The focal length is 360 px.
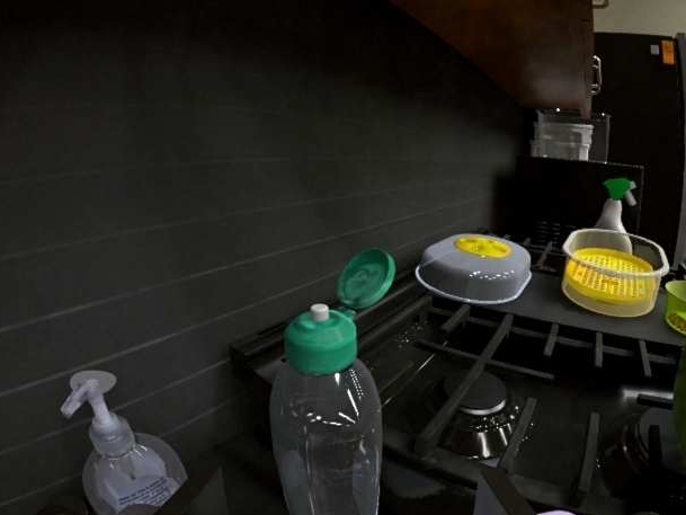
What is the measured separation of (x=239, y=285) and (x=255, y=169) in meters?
0.112

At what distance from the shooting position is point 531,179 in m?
0.875

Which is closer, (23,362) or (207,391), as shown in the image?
(23,362)

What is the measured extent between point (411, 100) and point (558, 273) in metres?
0.395

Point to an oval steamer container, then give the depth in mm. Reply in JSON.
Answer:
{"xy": [639, 300], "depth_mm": 360}

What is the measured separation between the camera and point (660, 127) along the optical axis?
940 mm

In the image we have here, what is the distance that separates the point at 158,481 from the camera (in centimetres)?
19.3

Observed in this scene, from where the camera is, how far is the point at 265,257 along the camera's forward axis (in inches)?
14.01

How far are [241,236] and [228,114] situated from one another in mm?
114

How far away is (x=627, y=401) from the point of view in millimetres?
301

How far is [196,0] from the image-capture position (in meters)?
0.230

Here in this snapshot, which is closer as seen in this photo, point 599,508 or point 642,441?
point 599,508

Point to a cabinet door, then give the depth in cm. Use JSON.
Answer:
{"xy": [588, 40], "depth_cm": 39.2}

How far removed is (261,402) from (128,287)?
6.30 inches

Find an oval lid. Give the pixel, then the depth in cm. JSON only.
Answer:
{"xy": [469, 269], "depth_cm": 45.3}

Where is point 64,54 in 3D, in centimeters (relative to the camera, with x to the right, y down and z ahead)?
(-19.7, -13.5, 16.5)

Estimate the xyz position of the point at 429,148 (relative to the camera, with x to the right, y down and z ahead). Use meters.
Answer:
(0.157, -0.197, 0.609)

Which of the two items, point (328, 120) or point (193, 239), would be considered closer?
point (193, 239)

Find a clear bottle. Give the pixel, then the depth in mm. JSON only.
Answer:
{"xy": [333, 411], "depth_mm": 128}

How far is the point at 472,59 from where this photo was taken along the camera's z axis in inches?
27.95

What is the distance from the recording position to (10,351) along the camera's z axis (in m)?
0.169
